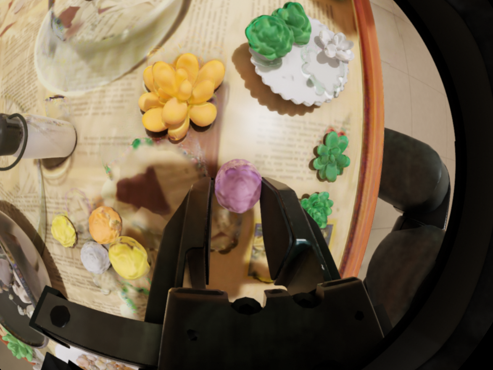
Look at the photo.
Operator: Could you estimate how far the green succulent at pixel (330, 160) is from the fingertips of the gripper (centimetres)?
Robot: 6.6 centimeters
Operator: Sideways move to line up with the large orange succulent at pixel (169, 97), please. (in centimetres)
Robot: Left: 3.9 centimeters
